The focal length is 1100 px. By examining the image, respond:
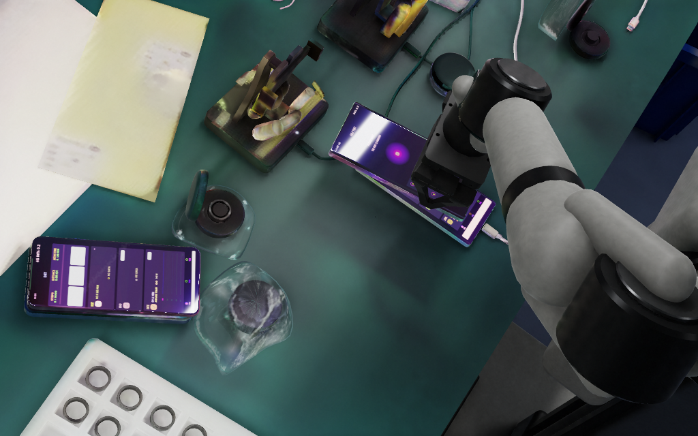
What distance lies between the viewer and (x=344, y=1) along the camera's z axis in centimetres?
132.8

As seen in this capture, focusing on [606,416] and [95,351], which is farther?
[606,416]

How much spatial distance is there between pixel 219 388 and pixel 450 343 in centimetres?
26.0

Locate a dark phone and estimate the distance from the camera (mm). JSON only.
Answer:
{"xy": [37, 313], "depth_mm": 1075}

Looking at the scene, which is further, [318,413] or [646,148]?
[646,148]

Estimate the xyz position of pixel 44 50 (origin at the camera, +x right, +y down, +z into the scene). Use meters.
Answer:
(-0.336, -0.186, 1.212)

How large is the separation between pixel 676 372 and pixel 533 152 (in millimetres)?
207

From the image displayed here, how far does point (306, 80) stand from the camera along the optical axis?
128.9 centimetres

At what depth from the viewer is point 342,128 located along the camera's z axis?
1.179 m

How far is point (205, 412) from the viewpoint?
1065 mm

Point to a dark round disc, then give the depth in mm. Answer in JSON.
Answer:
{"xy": [203, 201], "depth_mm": 1168}

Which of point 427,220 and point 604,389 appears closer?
point 604,389

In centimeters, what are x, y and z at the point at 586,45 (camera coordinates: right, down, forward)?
(30.4, -22.1, 140.6)

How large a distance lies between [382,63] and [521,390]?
0.724 meters

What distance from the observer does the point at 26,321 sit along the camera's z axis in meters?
1.081

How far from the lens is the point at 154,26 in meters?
1.261

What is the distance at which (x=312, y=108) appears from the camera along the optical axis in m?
1.249

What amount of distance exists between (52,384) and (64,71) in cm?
35.5

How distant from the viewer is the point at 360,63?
4.332 feet

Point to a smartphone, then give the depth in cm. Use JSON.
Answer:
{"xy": [385, 144], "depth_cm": 118.5}
